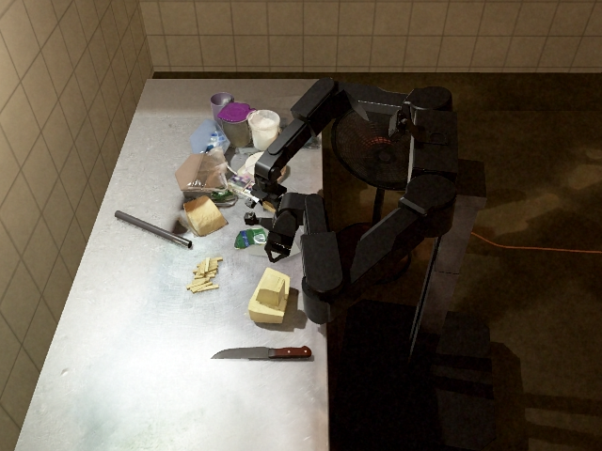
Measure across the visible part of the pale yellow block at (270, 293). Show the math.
Physical span ≈ 16.1 cm
Edge pixels: (263, 322), (276, 270)
Span in the image = √((276 − 263)² + (322 − 270)²) = 54 px
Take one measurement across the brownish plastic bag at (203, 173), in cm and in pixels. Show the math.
Physical span ≈ 19.1 cm
Edge pixels: (176, 181), (229, 166)
Span in the image = √((229 − 176)² + (181 − 166)²) = 55 px
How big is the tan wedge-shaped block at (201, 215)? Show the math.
Physical span ≈ 10.5 cm
Edge pixels: (188, 222), (217, 208)
Span in the image = √((217 − 188)² + (222 − 208)²) = 32 px
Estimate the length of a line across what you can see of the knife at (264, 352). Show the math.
Physical span ≈ 26.1 cm
Edge pixels: (215, 353), (311, 352)
Span in the image = √((311 − 215)² + (353 − 352)²) = 96 px
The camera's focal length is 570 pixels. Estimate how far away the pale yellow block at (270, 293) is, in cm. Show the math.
Distance = focal length × physical span ÷ span in the image = 570 × 16.1 ÷ 54 = 169.9 cm
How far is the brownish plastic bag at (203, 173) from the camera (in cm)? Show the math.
Distance = focal length × physical span ÷ span in the image = 570 × 19.1 ÷ 55 = 197.9 cm
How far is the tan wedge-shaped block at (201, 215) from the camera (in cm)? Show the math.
Distance = focal length × physical span ÷ span in the image = 570 × 10.5 ÷ 32 = 187.0 cm
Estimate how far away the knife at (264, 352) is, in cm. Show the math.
Distance = focal length × physical span ÷ span in the image = 570 × 26.1 ÷ 96 = 155.0 cm
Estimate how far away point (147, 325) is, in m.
1.61
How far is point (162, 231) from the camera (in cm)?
183.5
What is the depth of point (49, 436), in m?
1.40
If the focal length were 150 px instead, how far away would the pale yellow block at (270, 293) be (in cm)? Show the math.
Distance = focal length × physical span ÷ span in the image = 150 × 16.1 ÷ 54 = 44.7 cm
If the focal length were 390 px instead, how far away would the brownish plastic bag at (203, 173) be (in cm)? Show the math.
Distance = focal length × physical span ÷ span in the image = 390 × 19.1 ÷ 55 = 135.4 cm
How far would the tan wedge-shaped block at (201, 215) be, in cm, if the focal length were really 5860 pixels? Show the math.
Distance = focal length × physical span ÷ span in the image = 5860 × 10.5 ÷ 32 = 1922.8 cm
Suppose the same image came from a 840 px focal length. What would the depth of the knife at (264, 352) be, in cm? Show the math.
Distance = focal length × physical span ÷ span in the image = 840 × 26.1 ÷ 96 = 228.4 cm
